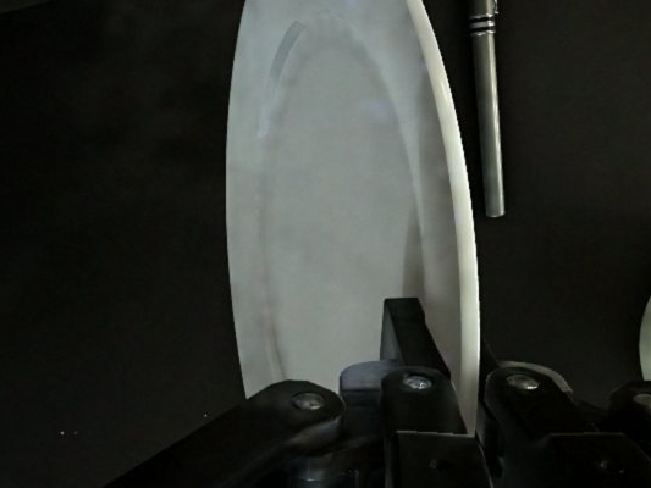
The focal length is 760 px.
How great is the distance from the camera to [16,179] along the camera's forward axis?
1.088 feet

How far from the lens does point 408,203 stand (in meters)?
0.166

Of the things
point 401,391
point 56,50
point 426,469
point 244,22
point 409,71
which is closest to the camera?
point 426,469

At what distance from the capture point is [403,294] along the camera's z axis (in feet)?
0.564

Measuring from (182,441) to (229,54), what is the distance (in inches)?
10.15

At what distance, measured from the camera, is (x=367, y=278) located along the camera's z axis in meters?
0.192

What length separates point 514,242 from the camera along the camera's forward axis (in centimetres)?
37.5

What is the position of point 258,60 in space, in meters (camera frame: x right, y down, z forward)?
(-0.022, -0.061, 0.254)

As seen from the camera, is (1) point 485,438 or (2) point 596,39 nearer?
(1) point 485,438

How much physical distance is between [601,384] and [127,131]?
0.885 ft

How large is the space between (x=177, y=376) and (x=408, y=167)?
0.229 m

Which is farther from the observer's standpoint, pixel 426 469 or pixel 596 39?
pixel 596 39

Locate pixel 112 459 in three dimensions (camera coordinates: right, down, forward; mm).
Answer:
(-102, 103, 363)

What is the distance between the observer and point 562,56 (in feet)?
1.186

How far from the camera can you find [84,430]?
358 mm

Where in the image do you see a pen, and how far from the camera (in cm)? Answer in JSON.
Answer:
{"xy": [491, 116], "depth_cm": 35.1}

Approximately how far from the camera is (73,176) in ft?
1.100

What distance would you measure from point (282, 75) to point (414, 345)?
129 mm
